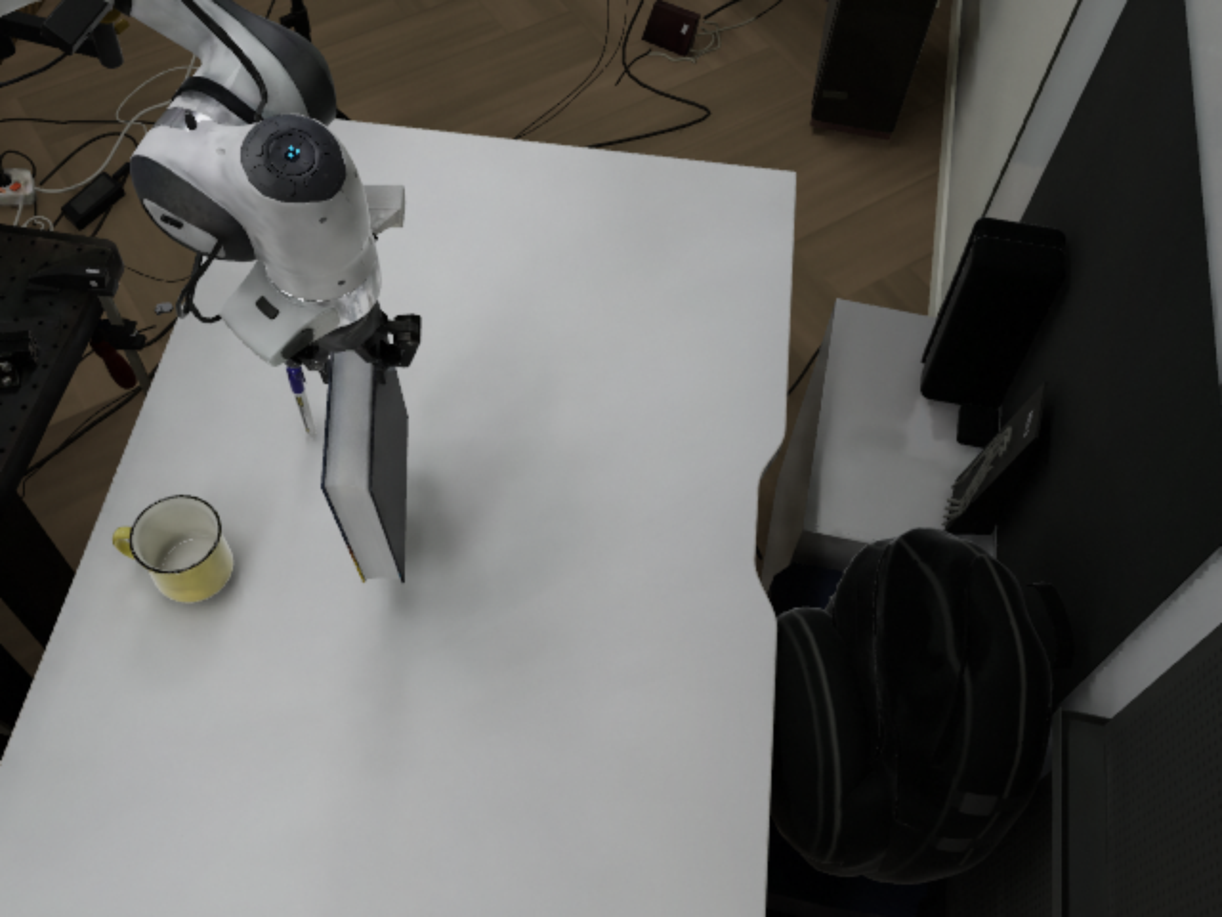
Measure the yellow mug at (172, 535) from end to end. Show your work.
Real size ≈ 12.1 cm
Endpoints: (145, 508), (223, 586)
Size in the image = √((223 − 145)² + (586 − 508)²) = 110 px
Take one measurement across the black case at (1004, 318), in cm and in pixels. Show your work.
Real size ≈ 13.0 cm
Endpoints: (947, 295), (1038, 332)
Size in the image = √((1038 − 947)² + (332 − 295)²) = 98 px
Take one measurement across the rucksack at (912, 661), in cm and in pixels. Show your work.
Real size ≈ 39.2 cm
Endpoints: (906, 884), (917, 527)
Size in the image = √((917 − 906)² + (884 − 527)²) = 357 px
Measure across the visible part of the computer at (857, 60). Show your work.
Real size ≈ 21.5 cm
Endpoints: (819, 54), (914, 70)
Size in the image = √((914 − 819)² + (70 − 54)²) = 96 px
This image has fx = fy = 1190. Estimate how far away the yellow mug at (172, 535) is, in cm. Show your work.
Distance = focal length × real size / size in the image = 1190 × 12.1 / 110 = 130.9 cm
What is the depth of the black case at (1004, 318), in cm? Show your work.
Distance = focal length × real size / size in the image = 1190 × 13.0 / 98 = 157.9 cm
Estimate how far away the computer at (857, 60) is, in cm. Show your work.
Distance = focal length × real size / size in the image = 1190 × 21.5 / 96 = 266.5 cm
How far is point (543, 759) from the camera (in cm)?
126.6
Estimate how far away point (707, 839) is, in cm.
122.9
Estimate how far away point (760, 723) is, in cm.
129.9
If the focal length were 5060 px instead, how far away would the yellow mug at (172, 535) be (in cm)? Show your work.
Distance = focal length × real size / size in the image = 5060 × 12.1 / 110 = 556.6 cm
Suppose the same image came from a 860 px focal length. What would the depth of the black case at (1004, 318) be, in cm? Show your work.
Distance = focal length × real size / size in the image = 860 × 13.0 / 98 = 114.1 cm
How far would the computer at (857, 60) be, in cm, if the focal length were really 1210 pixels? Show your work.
Distance = focal length × real size / size in the image = 1210 × 21.5 / 96 = 271.0 cm
